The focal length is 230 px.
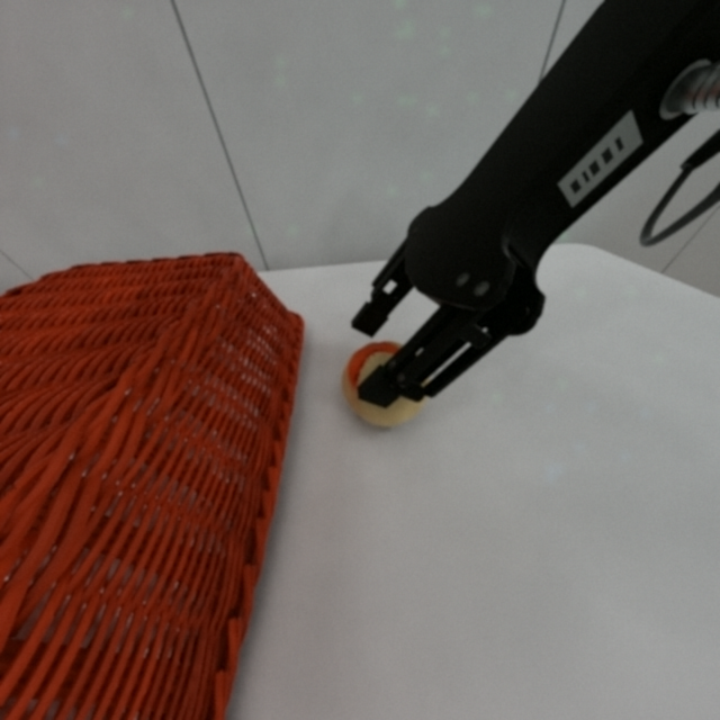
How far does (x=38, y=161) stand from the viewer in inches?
11.17

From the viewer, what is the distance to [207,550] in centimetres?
9.0

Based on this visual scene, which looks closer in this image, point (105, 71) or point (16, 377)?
point (16, 377)

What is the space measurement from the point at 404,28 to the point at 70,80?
1.171ft

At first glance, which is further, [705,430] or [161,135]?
[161,135]

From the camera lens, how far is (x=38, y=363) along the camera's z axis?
0.09m

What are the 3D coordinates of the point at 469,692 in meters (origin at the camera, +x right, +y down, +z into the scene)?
(0.040, 0.122, 0.084)

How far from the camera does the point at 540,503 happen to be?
0.12 metres

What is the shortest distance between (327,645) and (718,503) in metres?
0.21

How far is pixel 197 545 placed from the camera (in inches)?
3.44

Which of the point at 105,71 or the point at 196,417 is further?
the point at 105,71

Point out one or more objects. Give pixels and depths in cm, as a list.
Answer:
- reddish-brown basket [60,348]: 10.0 cm

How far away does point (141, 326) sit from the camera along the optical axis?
0.345 ft

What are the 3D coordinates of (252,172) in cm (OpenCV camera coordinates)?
(-14.3, -24.9, 30.2)

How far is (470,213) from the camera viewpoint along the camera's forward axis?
8.7 centimetres

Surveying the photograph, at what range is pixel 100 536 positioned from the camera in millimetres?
65

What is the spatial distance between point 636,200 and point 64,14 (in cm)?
72.3

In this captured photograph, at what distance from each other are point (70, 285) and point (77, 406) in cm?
14.6
